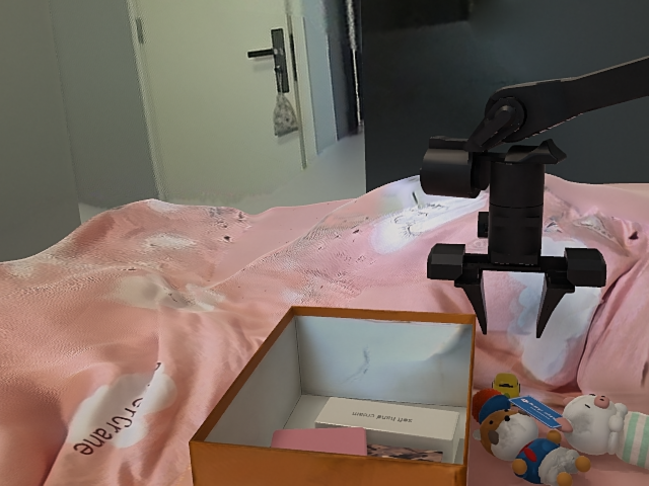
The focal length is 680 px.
(1) Please determine how far apart the plush keychain at column 499, row 433 and the white plush toy at column 605, row 433 are. Report lengths in meters. Round it.
Solution: Around 0.10 meters
(2) Camera distance of the pink duvet at column 278, row 256? Report lengths in meters. Round it.
Solution: Around 1.22 meters
(3) How far does the camera sit from the plush keychain at column 499, row 433? Report lengths in meters. Round it.
Solution: Around 0.65 meters
(4) If I'm looking through this camera, how far away is the white plush toy at column 605, row 433? Report lengths in meters. Round it.
Solution: Around 0.64 meters
(5) What's the camera depth reading for the surface at column 557, row 206? Report lengths in meters. Round it.
Solution: Around 0.95 meters
(6) Roughly how far is the pink duvet at column 278, row 256 from the surface at column 448, row 383 in the actual scene? Report lengths in meters. Round it.
Solution: Around 0.53 meters
(7) Which lies at a shorter distance from the camera: the surface at column 133, row 304 or the surface at column 448, row 383?
Solution: The surface at column 448, row 383
